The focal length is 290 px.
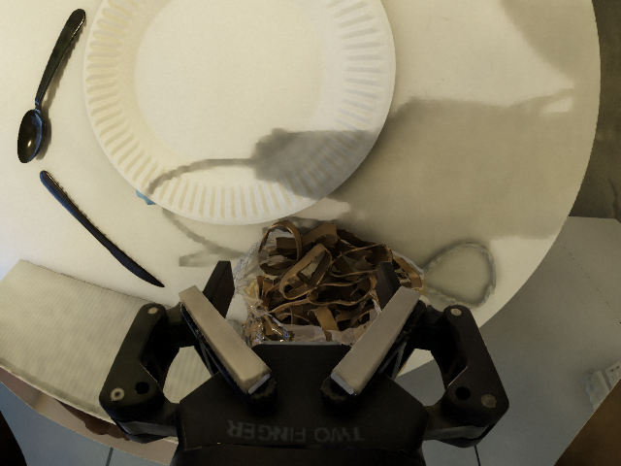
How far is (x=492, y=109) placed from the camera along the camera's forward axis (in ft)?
0.607

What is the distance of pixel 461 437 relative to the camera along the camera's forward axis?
3.08 inches

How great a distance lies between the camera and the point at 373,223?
0.819 feet

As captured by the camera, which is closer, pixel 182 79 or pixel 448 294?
pixel 182 79

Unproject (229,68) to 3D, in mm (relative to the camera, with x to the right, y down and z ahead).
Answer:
(-55, -111, 172)

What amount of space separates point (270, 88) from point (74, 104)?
17.4cm

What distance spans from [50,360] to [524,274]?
0.546 meters

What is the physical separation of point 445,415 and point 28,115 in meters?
0.363

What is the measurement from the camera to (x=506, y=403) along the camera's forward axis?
2.79 inches

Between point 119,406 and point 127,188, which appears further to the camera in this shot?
point 127,188

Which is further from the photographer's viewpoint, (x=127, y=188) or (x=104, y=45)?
(x=127, y=188)

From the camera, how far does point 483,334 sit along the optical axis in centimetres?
85.6

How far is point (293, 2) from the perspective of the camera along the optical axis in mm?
146

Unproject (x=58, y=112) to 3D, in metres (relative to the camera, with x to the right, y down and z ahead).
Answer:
(-0.223, -0.107, 0.177)

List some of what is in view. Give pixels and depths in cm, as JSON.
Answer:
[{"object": "black spoon", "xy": [28, 133], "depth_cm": 17.9}, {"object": "cable", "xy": [441, 294], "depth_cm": 29.8}]

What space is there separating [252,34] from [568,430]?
115.8cm

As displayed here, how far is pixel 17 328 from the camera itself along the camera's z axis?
0.206 m

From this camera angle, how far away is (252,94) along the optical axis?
0.184 meters
